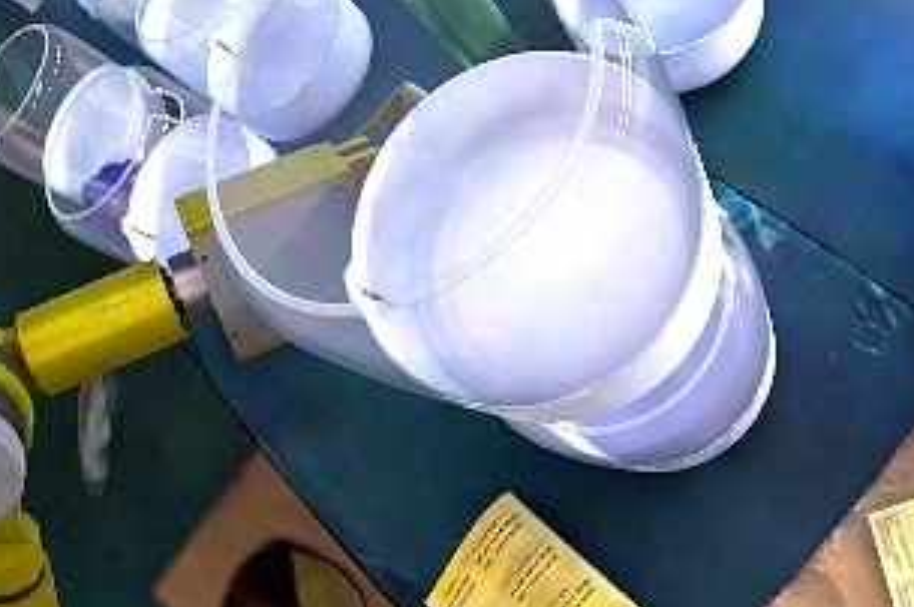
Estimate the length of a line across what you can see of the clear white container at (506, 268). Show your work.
Real size ≈ 21.5 cm
Edge pixels: (219, 80), (721, 231)
Apparent size = √((721 − 219)² + (231 − 80)²) = 524 px
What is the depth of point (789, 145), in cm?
59.8
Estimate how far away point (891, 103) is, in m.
0.57
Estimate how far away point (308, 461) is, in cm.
67.1
